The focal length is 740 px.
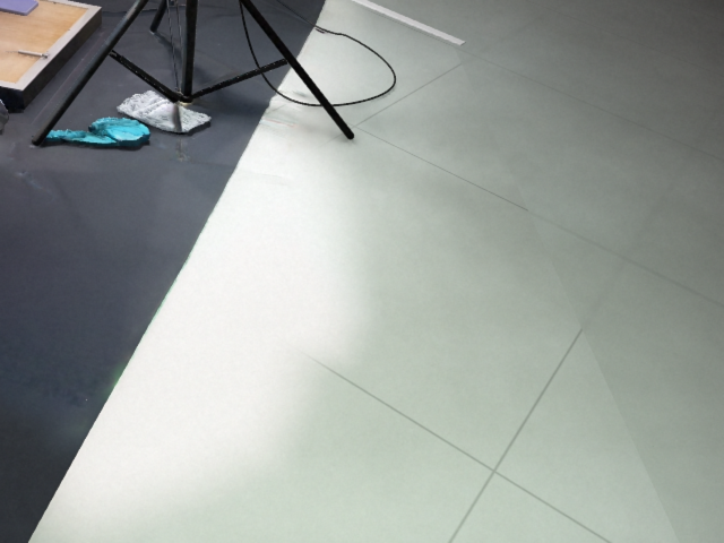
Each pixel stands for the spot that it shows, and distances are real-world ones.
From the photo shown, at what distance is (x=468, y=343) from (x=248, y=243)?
37.9cm

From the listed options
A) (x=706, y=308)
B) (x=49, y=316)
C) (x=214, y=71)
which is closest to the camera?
(x=49, y=316)

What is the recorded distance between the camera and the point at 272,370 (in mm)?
981

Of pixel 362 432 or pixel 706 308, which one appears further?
pixel 706 308

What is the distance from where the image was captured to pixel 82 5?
1647 mm

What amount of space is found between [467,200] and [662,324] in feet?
1.344

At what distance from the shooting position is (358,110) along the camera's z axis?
1603 millimetres

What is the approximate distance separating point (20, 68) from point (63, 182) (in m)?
0.334

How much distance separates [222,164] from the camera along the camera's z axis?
133.6cm

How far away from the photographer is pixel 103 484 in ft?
2.650

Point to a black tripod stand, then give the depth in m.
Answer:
(188,66), 1.436 m

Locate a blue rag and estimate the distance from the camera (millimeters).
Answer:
[117, 128], 1328 millimeters

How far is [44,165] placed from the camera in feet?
4.044

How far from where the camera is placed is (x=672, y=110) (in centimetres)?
194.1

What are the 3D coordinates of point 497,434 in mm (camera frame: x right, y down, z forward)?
(176, 213, 969)

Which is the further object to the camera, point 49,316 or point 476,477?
point 49,316

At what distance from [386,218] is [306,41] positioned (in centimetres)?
73.6

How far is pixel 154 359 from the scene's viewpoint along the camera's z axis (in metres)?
0.958

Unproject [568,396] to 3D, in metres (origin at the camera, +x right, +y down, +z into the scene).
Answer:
(0.292, 0.177, 1.049)
